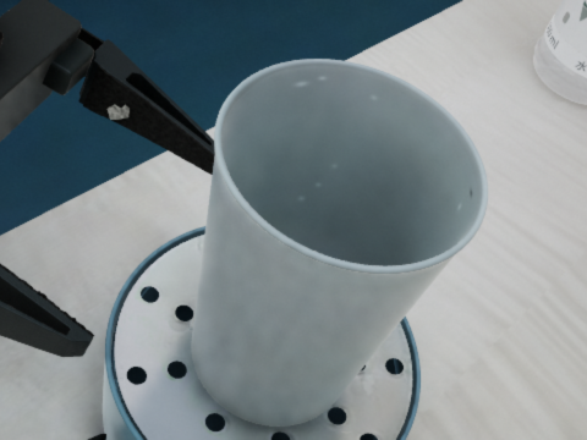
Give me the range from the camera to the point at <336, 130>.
24.3cm.
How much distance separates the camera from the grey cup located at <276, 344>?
21.8cm.
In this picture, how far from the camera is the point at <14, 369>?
30.9cm.
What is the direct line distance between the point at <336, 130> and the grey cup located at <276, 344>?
7.1cm.
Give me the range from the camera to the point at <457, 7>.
54.7cm.
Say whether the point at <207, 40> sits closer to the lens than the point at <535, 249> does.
No.
